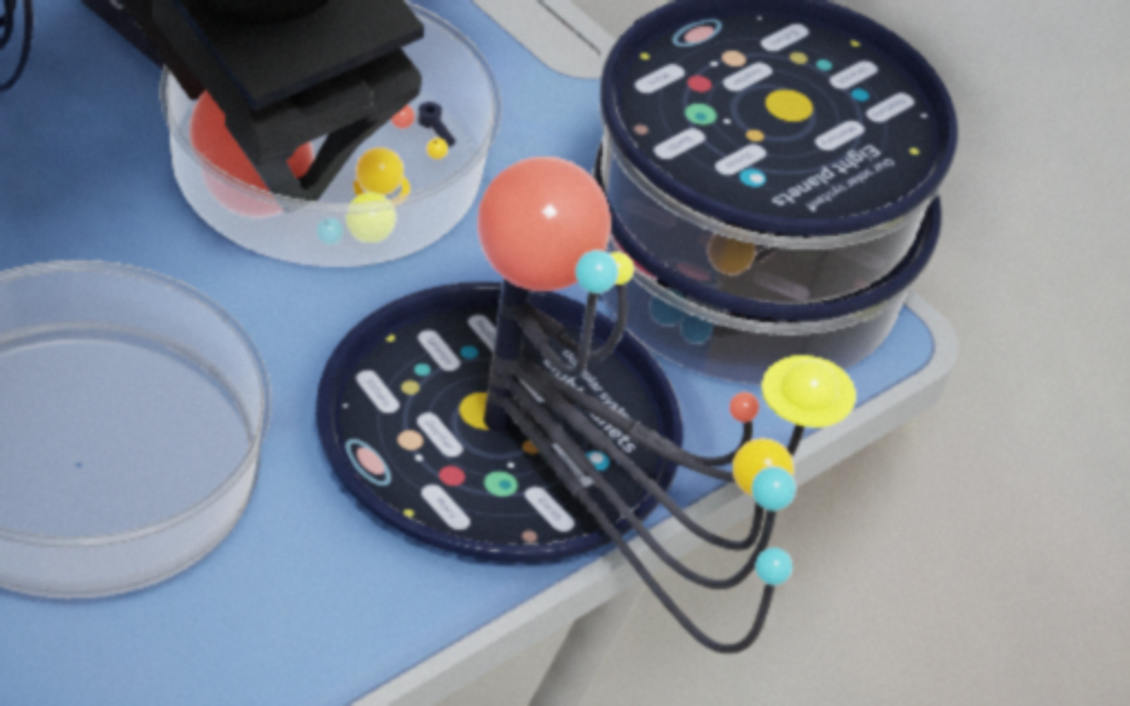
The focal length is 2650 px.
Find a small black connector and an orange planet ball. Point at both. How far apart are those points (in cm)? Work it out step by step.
Small black connector: at (433, 111), depth ≈ 101.2 cm
Orange planet ball: at (380, 164), depth ≈ 96.8 cm
Gap across the image ≈ 2.9 cm
Depth gap = 101.2 - 96.8 = 4.4 cm
Total distance = √(gap across the image² + depth gap²) = √(2.9² + 4.4²) = 5.3 cm
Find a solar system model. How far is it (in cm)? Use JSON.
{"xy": [477, 369], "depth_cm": 92.6}
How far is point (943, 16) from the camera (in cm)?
93.7
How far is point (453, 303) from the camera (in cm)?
94.5
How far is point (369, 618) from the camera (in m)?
0.848
